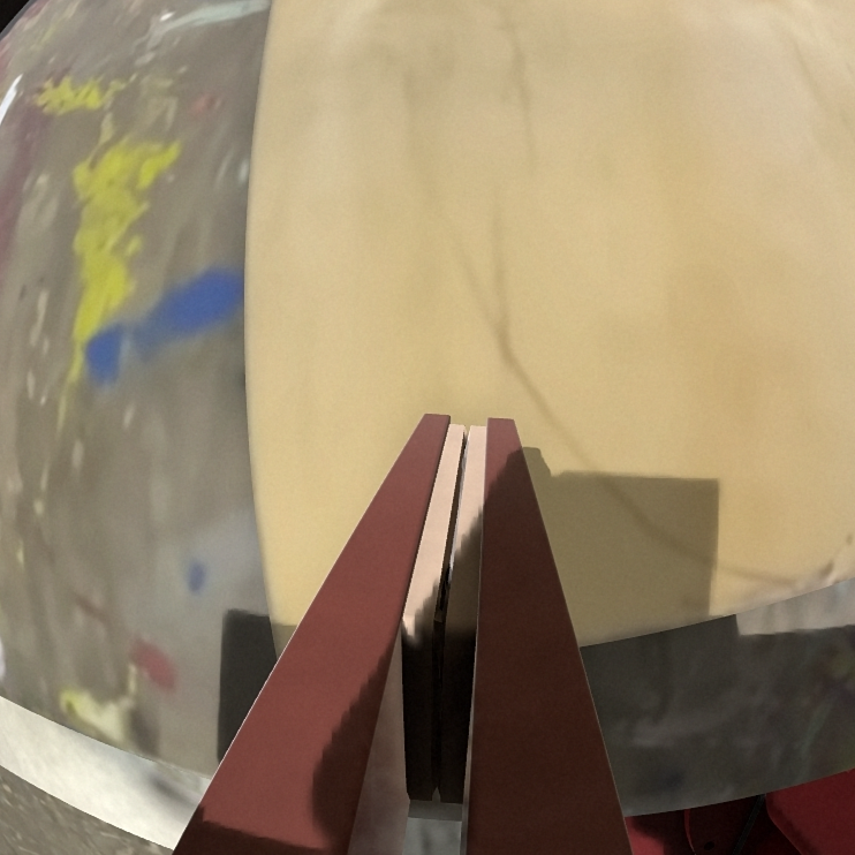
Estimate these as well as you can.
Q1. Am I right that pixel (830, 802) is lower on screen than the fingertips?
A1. Yes.

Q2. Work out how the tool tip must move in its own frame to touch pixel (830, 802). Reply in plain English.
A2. Reaching pixel (830, 802) means the fingers travel 20.7cm right, 24.6cm down and 6.3cm forward.

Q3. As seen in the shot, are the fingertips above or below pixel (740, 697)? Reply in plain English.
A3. In the shot, the fingertips are above pixel (740, 697).

